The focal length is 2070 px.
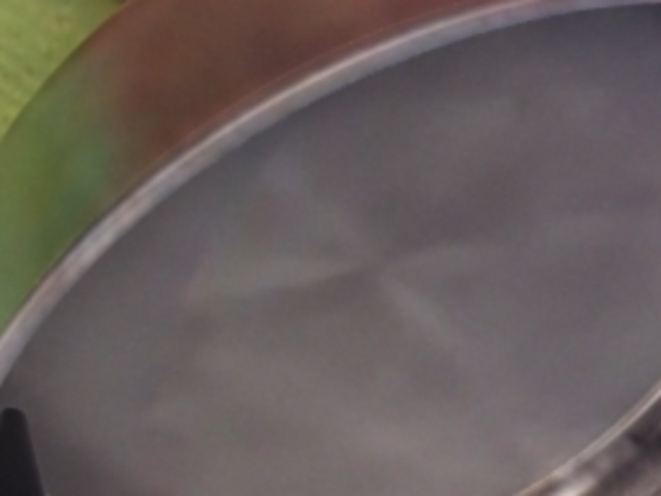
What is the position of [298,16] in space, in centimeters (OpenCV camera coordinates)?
(-0.2, -1.7, 15.4)

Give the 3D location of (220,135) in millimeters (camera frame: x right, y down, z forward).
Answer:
(-8, -8, 142)

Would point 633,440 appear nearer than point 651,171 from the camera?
No

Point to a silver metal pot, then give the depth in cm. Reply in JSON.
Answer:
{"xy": [386, 277], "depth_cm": 19.7}

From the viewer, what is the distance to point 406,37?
0.143m

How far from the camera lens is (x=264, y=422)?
0.668 ft

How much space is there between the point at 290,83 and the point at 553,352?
0.252 ft

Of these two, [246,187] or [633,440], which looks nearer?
[246,187]

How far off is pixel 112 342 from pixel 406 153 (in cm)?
3.2

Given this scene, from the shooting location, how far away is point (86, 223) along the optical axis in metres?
0.152

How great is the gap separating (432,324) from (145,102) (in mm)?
56

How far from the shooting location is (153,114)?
15.4cm

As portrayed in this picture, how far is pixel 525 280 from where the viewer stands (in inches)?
8.01

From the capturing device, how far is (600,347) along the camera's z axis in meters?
0.213

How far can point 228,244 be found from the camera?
18.8 cm

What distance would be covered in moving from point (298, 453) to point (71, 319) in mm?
33

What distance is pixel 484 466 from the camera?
219 mm
